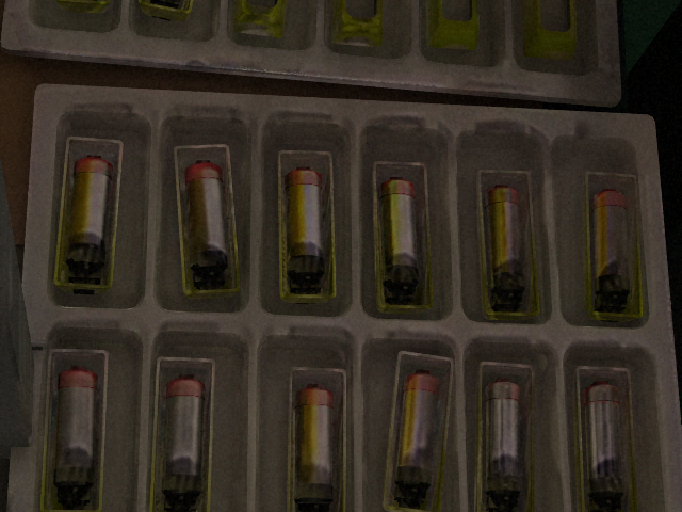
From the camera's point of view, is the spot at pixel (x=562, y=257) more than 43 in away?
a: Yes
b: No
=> b
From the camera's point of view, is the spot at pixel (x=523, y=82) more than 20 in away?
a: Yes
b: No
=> a
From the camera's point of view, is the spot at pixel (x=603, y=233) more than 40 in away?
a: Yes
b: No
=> b
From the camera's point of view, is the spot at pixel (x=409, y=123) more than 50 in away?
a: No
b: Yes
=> a
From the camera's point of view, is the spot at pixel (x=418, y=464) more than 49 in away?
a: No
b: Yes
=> a
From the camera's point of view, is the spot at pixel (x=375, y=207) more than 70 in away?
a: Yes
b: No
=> b
